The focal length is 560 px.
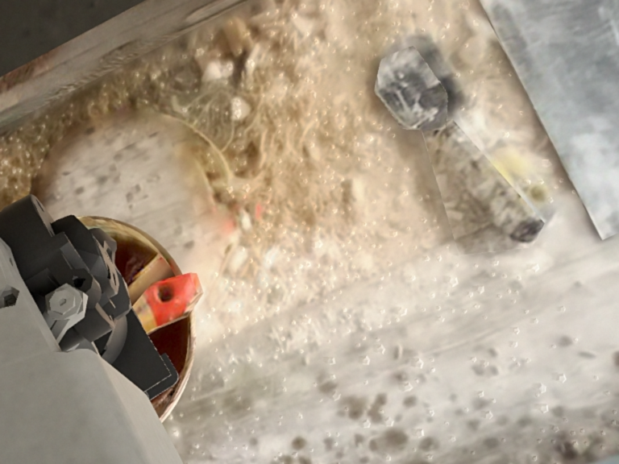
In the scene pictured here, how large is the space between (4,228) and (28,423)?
7.3 cm

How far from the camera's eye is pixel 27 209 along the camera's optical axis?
200 mm

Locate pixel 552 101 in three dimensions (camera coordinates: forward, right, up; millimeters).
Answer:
(434, 187, 100)

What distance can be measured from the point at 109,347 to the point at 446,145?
0.295 meters

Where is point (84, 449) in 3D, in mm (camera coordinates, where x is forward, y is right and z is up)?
(152, -61, -59)

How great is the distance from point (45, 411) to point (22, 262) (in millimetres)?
57

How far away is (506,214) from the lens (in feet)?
1.432

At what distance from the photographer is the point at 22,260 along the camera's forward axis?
0.190m

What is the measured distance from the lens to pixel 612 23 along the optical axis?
1.413ft

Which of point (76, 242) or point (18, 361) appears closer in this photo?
point (18, 361)

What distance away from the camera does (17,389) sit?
0.516ft

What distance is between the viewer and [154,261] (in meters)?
0.487

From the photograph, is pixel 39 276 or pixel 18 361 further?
pixel 39 276

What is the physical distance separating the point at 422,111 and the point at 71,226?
31.1cm

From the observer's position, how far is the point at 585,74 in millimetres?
431

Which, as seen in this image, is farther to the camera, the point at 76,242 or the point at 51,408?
the point at 76,242

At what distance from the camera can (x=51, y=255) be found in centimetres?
19.2
